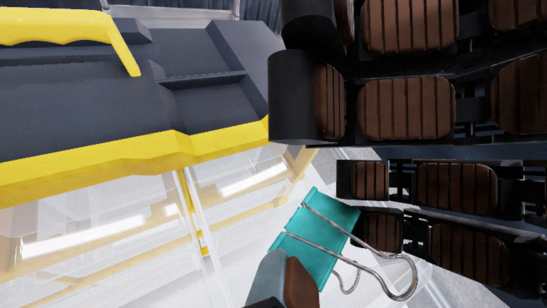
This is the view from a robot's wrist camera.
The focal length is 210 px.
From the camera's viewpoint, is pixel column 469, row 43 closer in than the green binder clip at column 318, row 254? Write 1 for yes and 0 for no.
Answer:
1
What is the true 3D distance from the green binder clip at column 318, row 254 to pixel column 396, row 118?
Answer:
Measured in 3D, the distance from the green binder clip at column 318, row 254 to pixel column 396, row 118 is 0.066 m.
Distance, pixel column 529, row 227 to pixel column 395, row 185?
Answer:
A string stretched from pixel column 529, row 227 to pixel column 395, row 185 would measure 1.392 m.
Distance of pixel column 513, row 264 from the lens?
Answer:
Pixel column 513, row 264 is at a depth of 0.071 m.
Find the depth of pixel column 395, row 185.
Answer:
Pixel column 395, row 185 lies at roughly 0.102 m from the camera.
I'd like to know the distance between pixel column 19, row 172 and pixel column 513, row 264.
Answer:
The 3D distance between pixel column 19, row 172 and pixel column 513, row 264 comes to 0.194 m.
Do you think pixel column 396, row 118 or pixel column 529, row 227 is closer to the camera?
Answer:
Of pixel column 396, row 118 and pixel column 529, row 227, the shallower in depth is pixel column 396, row 118.
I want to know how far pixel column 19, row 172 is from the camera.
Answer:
The distance from the camera to pixel column 19, row 172 comes out to 0.090 m.
